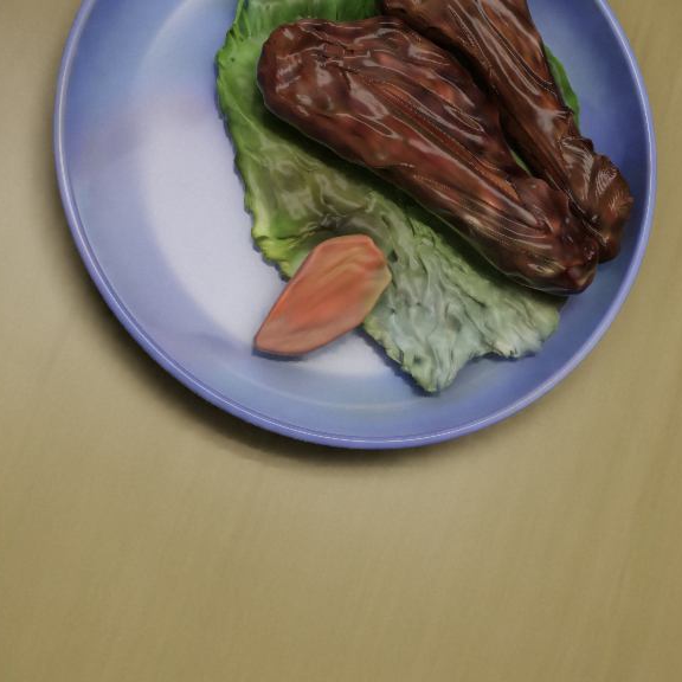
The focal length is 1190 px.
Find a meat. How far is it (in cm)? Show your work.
Pixel: (361, 85)
Opposite edges: (279, 26), (597, 248)
Size in the image = √((597 - 279)² + (248 - 26)²) = 388 px
True size ≈ 13.3 cm
Distance = focal length · true size / size in the image = 1190 · 13.3 / 388 = 40.8 cm
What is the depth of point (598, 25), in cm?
43.6
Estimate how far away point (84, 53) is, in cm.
39.8
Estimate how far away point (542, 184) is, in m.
0.414
